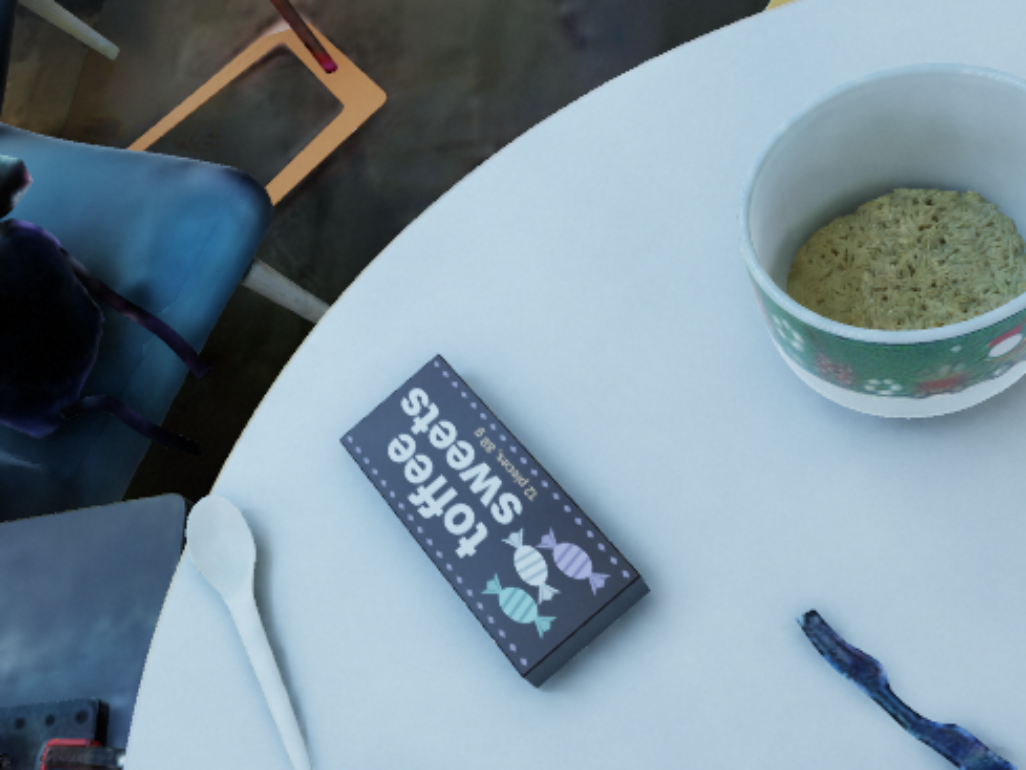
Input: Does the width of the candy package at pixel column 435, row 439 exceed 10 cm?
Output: No.
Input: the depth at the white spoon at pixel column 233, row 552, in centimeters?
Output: 55.1
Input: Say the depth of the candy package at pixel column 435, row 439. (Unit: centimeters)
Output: 51.3
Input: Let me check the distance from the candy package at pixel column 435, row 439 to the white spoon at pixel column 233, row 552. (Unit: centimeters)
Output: 12.1
